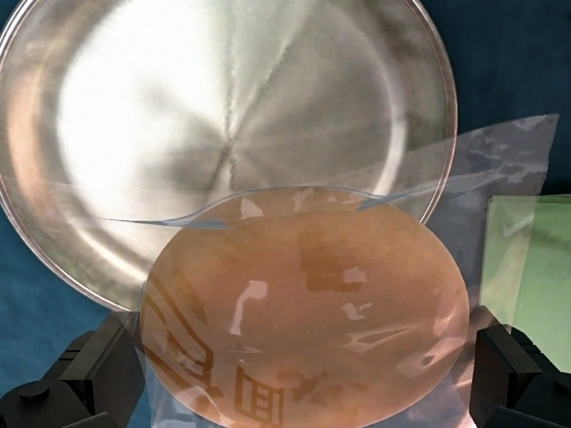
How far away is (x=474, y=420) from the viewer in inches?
5.15

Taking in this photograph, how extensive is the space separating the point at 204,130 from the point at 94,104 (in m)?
0.033

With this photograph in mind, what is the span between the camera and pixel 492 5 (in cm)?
17.0

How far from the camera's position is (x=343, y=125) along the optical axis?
183mm

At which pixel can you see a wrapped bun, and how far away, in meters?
(396, 247), 0.112 meters

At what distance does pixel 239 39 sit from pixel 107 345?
0.301ft

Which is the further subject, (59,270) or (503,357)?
(59,270)

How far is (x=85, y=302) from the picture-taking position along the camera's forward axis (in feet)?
0.697

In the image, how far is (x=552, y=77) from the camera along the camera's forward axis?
18.5 centimetres

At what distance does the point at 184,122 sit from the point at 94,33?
0.036 m

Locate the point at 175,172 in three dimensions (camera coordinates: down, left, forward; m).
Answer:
(-0.013, 0.036, 0.185)

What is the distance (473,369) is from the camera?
131 mm

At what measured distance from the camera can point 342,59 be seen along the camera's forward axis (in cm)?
17.1

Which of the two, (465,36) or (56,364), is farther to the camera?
(465,36)

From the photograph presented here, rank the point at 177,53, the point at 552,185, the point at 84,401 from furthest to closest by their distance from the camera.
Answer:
the point at 552,185 > the point at 177,53 > the point at 84,401

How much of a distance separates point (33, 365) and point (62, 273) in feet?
0.211

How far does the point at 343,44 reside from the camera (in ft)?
0.552

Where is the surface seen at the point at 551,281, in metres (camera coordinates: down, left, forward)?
(0.028, -0.109, 0.234)
